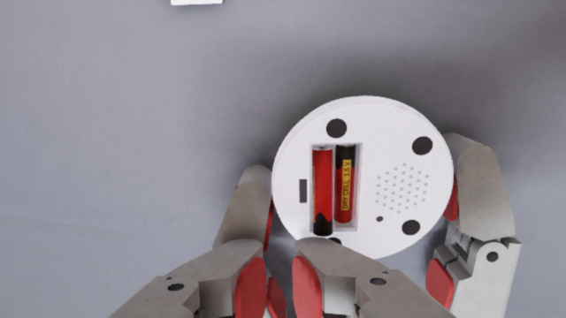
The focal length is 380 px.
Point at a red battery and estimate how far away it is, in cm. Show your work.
Location: (325, 192)
Endpoints: (322, 150), (322, 236)
Span in pixels = 236 - 150 = 86 px
Actual span ≈ 4.3 cm
Distance = focal length · actual span / span in pixels = 380 · 4.3 / 86 = 19.0 cm
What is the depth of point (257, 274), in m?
0.168
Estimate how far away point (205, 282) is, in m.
0.145
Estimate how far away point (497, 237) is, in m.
0.189
